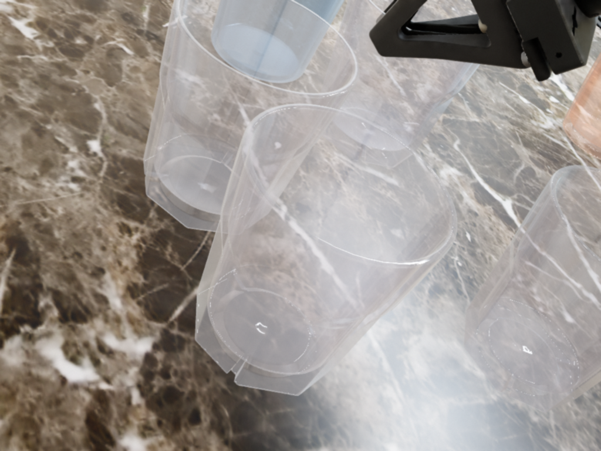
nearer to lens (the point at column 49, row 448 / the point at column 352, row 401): The point at column 49, row 448.
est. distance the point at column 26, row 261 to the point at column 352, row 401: 14 centimetres.
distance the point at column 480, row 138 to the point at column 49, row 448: 37 centimetres.
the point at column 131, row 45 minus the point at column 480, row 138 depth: -9 centimetres.
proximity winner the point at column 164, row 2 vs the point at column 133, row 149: The point at column 133, row 149.
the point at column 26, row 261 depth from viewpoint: 31 centimetres.
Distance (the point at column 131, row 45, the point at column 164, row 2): 7 centimetres.
